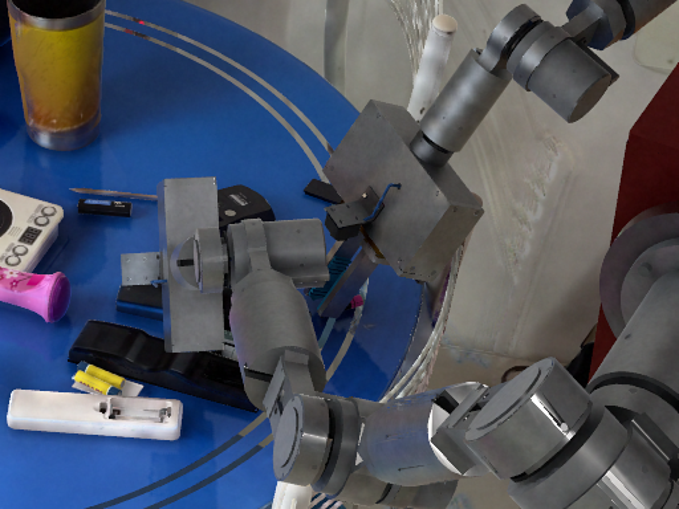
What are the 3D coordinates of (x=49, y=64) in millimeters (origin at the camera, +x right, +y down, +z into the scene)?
(-269, -177, 2428)

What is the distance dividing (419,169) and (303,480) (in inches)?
19.66

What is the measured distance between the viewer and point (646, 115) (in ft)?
5.615

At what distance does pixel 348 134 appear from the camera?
230.6 centimetres

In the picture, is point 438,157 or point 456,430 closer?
point 456,430

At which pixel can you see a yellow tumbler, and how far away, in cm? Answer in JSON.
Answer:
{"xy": [56, 92], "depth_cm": 245.1}

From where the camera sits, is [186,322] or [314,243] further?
[186,322]

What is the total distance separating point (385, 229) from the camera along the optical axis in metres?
2.259

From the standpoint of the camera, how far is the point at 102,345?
2273 mm

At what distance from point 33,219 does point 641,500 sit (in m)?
0.981

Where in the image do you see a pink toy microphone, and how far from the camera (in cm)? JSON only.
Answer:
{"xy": [47, 293], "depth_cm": 228.8}

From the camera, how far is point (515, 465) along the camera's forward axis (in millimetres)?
1534

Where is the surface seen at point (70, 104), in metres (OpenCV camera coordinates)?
(-0.253, -0.142, 2.465)

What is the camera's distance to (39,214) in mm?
2388

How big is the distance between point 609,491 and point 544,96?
2.328 feet

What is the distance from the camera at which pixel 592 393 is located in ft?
5.275

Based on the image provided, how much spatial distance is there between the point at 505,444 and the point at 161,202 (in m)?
0.730

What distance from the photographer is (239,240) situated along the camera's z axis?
2008 millimetres

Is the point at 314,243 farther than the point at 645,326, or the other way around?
the point at 314,243

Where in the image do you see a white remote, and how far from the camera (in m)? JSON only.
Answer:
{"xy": [57, 415], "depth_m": 2.208}
